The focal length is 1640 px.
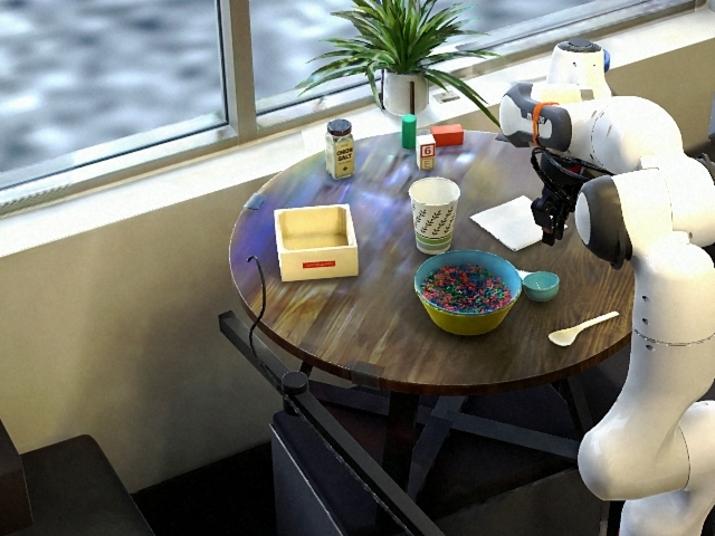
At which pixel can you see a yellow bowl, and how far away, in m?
(440, 316), 2.646 m

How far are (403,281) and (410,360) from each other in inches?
8.23

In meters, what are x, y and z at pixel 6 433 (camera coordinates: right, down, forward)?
(-0.681, 0.322, 3.188)

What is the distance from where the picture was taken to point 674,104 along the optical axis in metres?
3.940

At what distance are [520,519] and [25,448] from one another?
111.2cm

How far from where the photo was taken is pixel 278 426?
3.162 m

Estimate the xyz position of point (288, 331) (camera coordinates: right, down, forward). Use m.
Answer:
(-0.113, 0.104, 2.700)

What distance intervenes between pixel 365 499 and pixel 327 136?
667mm

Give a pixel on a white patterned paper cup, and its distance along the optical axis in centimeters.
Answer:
(439, 198), 287.4 centimeters

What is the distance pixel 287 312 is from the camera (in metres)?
2.740

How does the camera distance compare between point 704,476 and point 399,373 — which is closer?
point 704,476

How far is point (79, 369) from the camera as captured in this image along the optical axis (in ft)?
11.447

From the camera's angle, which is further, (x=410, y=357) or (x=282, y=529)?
(x=282, y=529)

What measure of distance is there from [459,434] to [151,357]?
0.795 meters

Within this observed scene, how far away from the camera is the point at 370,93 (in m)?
3.636

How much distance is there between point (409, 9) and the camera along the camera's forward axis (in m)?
3.417

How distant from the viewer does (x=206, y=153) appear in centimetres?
349.4

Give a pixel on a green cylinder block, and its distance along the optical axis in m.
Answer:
(411, 132), 3.121 m

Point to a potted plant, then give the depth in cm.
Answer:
(389, 54), 351.0 cm

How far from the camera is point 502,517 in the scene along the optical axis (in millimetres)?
3074

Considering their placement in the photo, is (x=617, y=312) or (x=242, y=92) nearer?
(x=617, y=312)

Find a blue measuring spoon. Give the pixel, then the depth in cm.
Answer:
(536,292), 272.4 cm

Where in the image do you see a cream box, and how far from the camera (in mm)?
(307,245), 2884 mm
